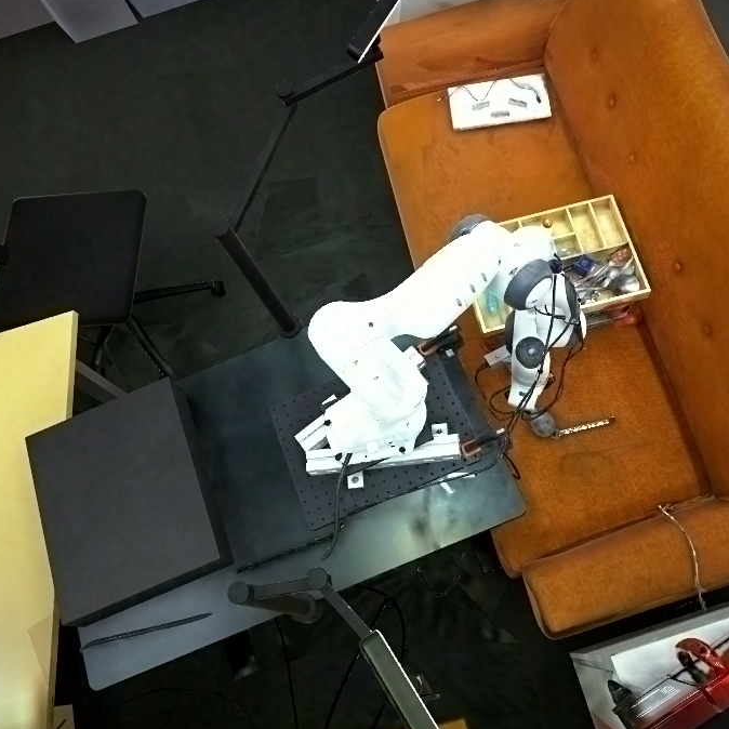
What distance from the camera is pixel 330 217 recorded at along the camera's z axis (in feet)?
9.476

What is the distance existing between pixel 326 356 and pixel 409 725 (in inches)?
23.76

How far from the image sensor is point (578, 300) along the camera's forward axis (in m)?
1.719

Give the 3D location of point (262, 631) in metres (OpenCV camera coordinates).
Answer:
(-0.317, 0.829, 2.413)

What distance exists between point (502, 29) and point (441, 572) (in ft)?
5.552

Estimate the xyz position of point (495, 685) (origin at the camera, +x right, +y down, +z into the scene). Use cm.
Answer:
(38.2, 93.1, 223.7)

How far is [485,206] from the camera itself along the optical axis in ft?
7.509

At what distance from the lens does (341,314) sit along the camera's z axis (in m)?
1.344

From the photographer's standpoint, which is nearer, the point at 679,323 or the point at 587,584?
the point at 587,584

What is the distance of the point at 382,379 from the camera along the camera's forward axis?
128.5 cm

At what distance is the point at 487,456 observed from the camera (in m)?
1.660

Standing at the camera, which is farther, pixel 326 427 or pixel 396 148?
pixel 396 148

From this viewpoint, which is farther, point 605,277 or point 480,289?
point 605,277

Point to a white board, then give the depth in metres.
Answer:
[508,105], 2.383 metres

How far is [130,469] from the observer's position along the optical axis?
67.20 inches

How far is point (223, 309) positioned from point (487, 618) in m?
1.408

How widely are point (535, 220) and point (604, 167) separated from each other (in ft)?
0.874

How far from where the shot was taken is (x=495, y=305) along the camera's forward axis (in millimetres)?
2020
